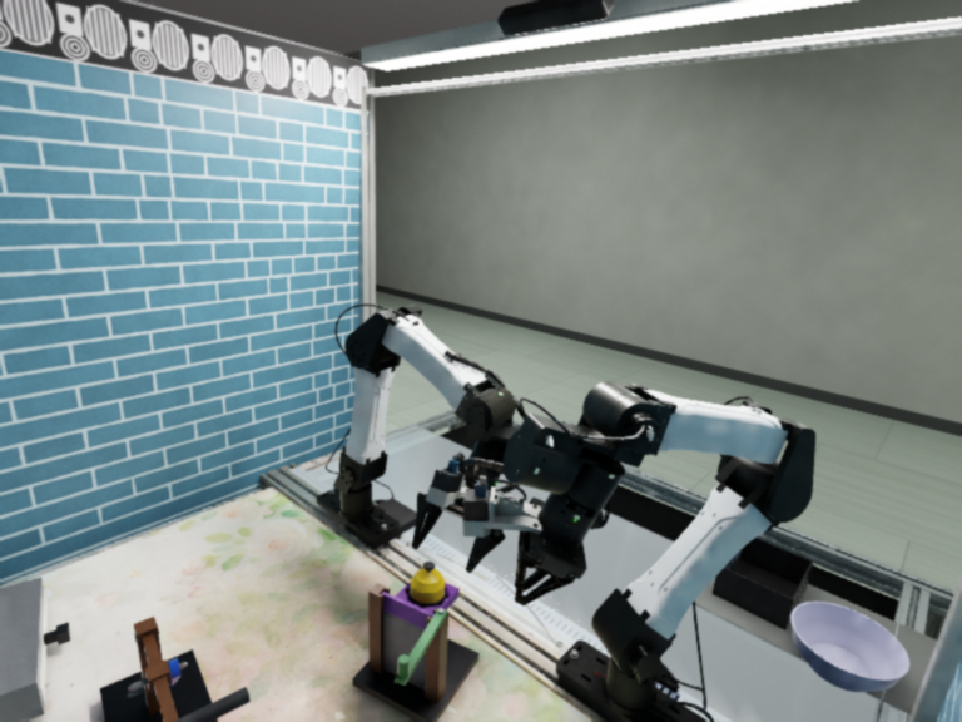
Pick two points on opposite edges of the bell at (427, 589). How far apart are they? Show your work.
Real size: about 5.9 cm
Opposite edges: (427, 561), (427, 607)
Size in the image = 607 - 561 = 46 px
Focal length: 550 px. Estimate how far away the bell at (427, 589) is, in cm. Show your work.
Depth = focal length * real size / size in the image = 550 * 5.9 / 46 = 70.5 cm
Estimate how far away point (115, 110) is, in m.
0.91
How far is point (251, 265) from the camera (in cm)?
114.9
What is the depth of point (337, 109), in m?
1.20
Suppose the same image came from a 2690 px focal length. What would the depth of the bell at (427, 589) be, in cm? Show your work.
Depth = focal length * real size / size in the image = 2690 * 5.9 / 46 = 345.0 cm
